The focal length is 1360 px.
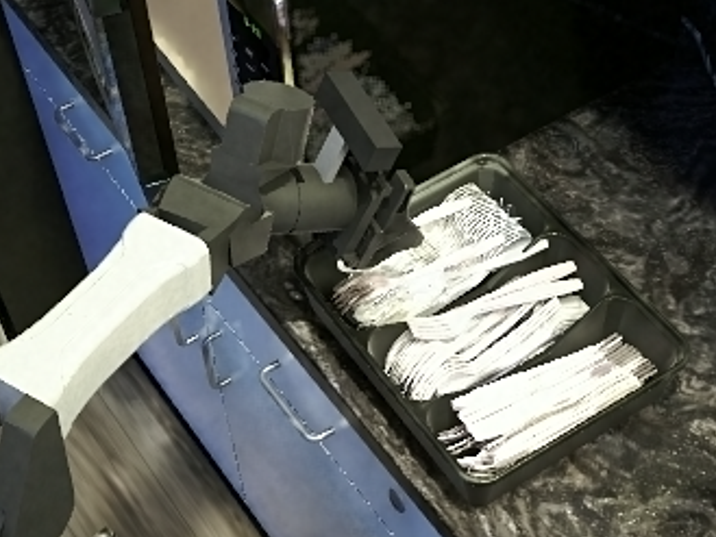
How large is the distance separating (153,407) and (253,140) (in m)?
1.24

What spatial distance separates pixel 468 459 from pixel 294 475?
509mm

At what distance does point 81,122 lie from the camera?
1708 mm

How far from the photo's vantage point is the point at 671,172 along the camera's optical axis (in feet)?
4.66

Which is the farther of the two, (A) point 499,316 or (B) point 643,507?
(A) point 499,316

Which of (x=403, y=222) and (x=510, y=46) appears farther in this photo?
(x=510, y=46)

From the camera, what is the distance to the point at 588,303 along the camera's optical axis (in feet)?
4.27

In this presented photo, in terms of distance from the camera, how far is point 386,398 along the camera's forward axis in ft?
4.13

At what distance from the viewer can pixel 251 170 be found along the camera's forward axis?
1.04 metres

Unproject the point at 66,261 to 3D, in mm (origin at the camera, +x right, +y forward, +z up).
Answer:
(-472, 2189, 11)

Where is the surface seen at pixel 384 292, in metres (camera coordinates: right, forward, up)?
(0.024, 1.260, -0.022)

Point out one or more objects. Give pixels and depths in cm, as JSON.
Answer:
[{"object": "white spoons", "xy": [445, 288], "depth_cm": 127.9}, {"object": "white fork", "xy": [379, 279], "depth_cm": 126.8}]

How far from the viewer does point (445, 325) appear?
1258 mm

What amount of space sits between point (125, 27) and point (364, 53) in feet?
0.69

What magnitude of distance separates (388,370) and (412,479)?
115 millimetres

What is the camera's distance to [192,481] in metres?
2.11

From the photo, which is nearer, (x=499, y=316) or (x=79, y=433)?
(x=499, y=316)

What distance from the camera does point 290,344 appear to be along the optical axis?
132.7 centimetres
